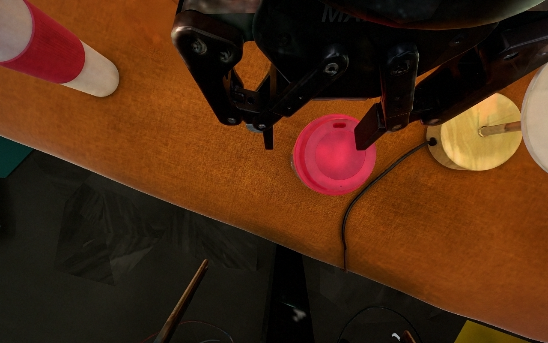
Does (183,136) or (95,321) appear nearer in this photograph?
(183,136)

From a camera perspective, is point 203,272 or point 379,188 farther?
point 379,188

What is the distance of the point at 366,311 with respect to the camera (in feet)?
2.686

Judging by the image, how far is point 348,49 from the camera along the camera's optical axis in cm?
6.7

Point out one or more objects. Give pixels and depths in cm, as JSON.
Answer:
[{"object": "lamp cord", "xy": [415, 149], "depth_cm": 28.8}]

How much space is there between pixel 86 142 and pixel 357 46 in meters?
0.489

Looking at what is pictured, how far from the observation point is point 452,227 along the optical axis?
0.319 metres

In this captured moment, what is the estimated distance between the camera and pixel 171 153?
1.095ft

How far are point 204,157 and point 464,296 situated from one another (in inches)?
22.39

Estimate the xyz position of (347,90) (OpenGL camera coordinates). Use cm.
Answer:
(3.6, 3.9, -8.8)

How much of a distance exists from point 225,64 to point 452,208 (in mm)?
427

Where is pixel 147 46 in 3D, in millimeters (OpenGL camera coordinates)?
(-223, 218, -315)

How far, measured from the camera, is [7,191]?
866mm

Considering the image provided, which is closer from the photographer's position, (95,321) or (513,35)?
(513,35)

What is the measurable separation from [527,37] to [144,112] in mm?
419

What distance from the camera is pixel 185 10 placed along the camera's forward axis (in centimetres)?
6.1

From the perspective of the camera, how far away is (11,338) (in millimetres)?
970

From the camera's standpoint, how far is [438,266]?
1.097ft
